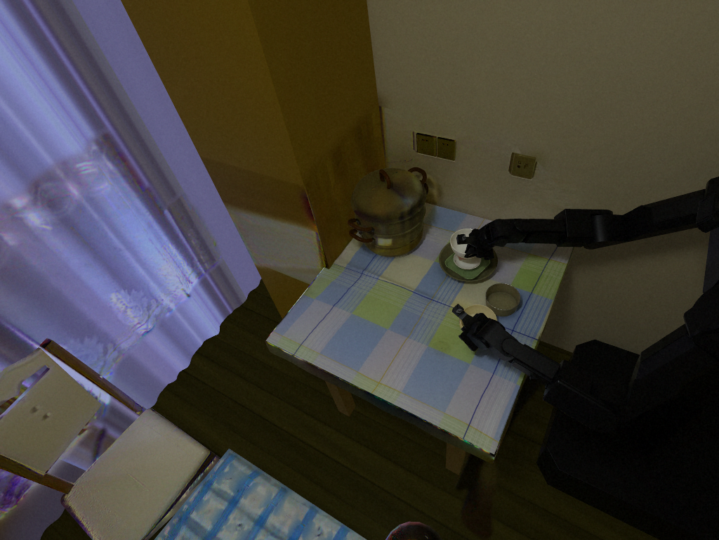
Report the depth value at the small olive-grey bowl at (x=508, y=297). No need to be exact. Measured from the camera, the small olive-grey bowl at (x=508, y=297) is 149 cm away.
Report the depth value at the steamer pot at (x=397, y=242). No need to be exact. Measured from the camera, the steamer pot at (x=397, y=242) is 159 cm away.
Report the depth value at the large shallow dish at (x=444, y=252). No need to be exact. Measured from the camera, the large shallow dish at (x=444, y=252) is 163 cm away.
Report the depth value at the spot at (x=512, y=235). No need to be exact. Measured from the camera, the spot at (x=512, y=235) is 132 cm away.
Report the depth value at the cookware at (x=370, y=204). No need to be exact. Measured from the camera, the cookware at (x=370, y=204) is 149 cm away.
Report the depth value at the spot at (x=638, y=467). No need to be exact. Measured from the camera, the spot at (x=638, y=467) is 154 cm away.
